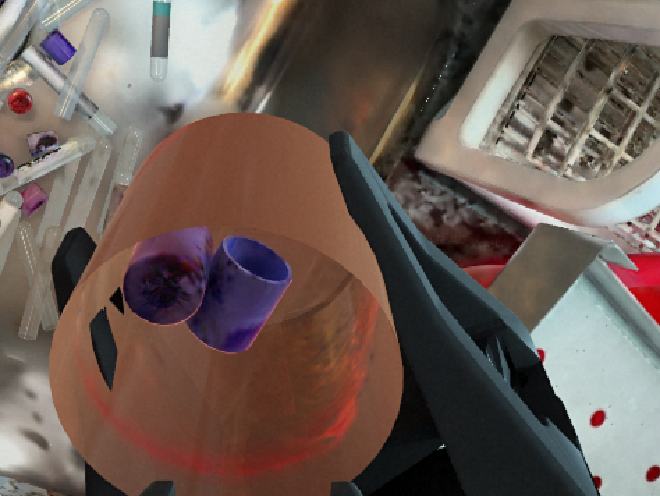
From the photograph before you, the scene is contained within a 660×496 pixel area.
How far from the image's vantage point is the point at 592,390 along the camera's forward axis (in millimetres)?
423

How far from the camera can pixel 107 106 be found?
0.634 meters

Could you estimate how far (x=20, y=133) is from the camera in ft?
2.022

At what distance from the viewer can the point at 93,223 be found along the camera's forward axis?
650 mm

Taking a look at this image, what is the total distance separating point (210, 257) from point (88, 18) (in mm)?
474

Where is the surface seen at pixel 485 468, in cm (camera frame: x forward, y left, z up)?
(16.2, -2.6, -3.7)

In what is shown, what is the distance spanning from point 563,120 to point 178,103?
277 mm

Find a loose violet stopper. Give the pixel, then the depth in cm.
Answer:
(248, 287), 18.1 cm

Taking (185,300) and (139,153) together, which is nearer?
(185,300)

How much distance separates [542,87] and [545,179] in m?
0.111

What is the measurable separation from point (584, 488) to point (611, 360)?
0.893ft

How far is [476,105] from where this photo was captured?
476 millimetres

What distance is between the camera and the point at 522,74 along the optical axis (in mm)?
496

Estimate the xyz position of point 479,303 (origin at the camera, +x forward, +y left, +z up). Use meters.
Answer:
(0.198, -0.031, -0.011)

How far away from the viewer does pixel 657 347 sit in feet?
1.402

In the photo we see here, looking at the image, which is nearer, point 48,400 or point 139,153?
point 48,400

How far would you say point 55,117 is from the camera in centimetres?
62.3

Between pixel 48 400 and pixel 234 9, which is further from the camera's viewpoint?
pixel 234 9
